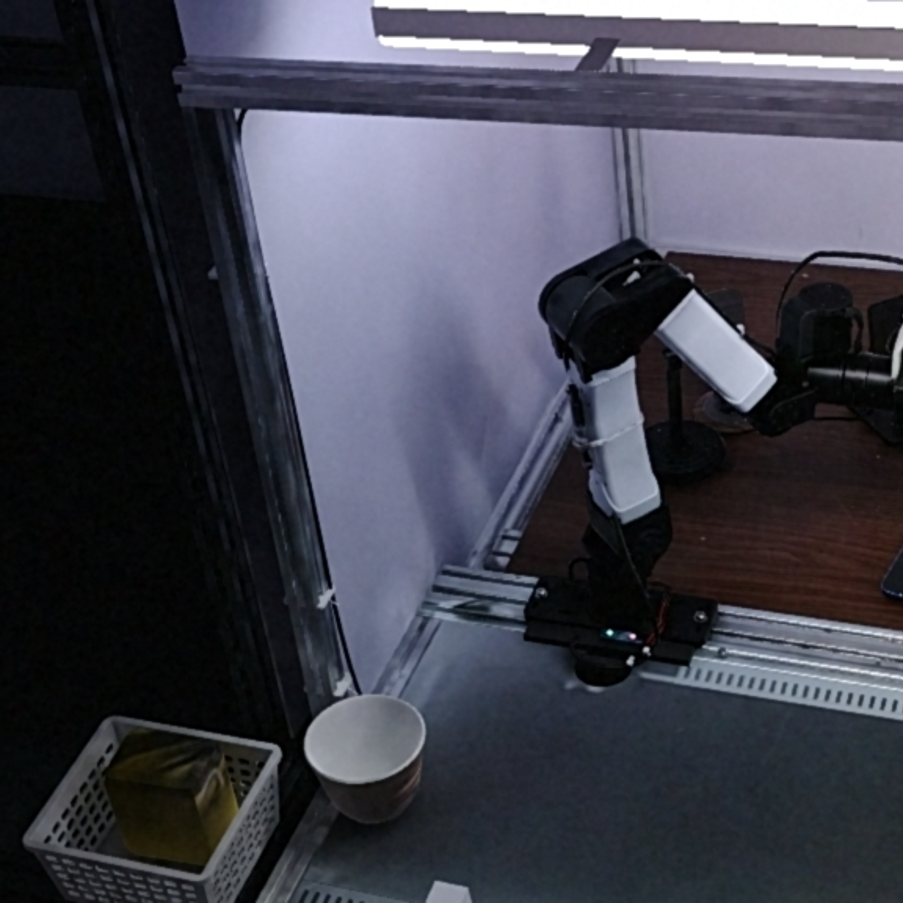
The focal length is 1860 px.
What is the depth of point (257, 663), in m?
1.808
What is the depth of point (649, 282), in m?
1.736
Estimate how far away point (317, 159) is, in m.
1.675
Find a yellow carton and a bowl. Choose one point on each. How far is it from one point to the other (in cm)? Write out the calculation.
Yellow carton: pixel (193, 806), depth ≈ 171.1 cm
Bowl: pixel (367, 732), depth ≈ 181.9 cm
Gap in the image plane ≈ 16.0 cm
Depth gap = 181.9 − 171.1 = 10.8 cm
Total distance = √(gap in the image plane² + depth gap²) = √(16.0² + 10.8²) = 19.3 cm
